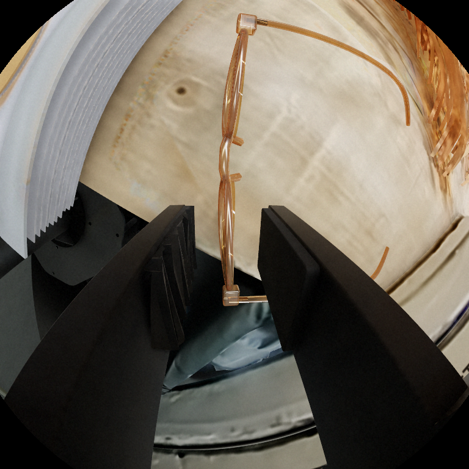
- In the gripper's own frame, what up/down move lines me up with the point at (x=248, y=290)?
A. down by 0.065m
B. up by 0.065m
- A.
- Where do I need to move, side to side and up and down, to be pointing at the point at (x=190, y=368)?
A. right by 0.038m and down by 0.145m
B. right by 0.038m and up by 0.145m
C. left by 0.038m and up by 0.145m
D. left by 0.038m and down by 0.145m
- D.
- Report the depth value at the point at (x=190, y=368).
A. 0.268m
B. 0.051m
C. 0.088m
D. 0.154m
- D.
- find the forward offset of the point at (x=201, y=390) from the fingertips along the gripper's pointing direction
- 0.016m.
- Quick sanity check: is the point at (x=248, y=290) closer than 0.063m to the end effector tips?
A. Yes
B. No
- B.
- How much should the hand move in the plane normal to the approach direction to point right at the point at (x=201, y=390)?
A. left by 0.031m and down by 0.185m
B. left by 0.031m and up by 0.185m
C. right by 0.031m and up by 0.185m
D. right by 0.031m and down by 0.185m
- A.
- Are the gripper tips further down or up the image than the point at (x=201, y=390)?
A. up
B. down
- A.
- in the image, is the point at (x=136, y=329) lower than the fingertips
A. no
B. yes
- B.
